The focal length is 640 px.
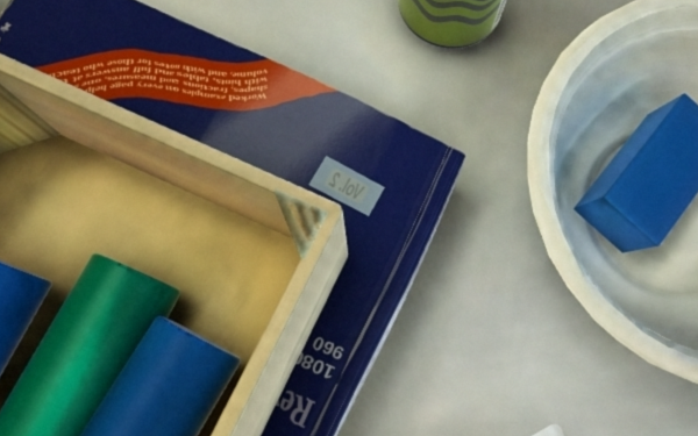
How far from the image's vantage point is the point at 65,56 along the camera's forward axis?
0.835 ft

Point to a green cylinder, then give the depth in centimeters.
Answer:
(77, 384), 19.7 centimeters

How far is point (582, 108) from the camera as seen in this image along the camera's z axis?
10.53 inches

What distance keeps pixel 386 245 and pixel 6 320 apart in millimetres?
121

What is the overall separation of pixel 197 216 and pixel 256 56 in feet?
0.221

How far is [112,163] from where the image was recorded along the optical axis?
9.49 inches

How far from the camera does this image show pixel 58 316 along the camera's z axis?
206mm

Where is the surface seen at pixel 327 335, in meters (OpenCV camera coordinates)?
(-0.006, 0.041, 0.228)

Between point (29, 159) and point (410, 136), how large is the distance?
0.136 m

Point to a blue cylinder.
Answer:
[161, 391]

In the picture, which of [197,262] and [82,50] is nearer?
[197,262]

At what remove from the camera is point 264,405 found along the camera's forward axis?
0.194 meters

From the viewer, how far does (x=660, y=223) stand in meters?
0.242

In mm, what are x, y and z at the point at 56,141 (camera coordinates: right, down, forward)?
(-103, -28, 244)

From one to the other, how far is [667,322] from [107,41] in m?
0.249

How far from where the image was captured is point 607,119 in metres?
0.278

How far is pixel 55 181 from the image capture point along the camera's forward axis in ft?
0.787

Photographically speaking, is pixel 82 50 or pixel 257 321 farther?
pixel 82 50
